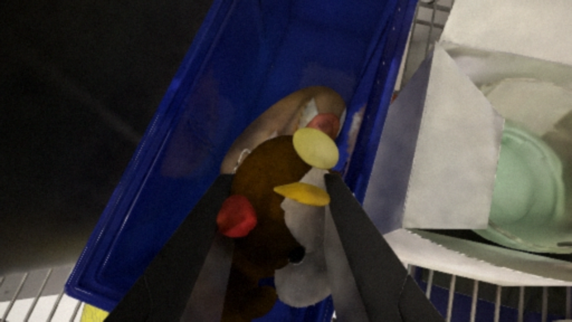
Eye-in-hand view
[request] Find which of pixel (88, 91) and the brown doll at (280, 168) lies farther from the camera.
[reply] pixel (88, 91)
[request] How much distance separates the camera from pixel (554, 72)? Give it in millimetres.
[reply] 206 mm
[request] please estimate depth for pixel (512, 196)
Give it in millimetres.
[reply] 221 mm
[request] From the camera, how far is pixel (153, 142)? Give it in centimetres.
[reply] 19.0 cm
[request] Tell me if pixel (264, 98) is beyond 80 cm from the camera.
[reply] no
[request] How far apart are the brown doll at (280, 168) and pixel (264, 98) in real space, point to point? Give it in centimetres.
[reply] 27.3 cm
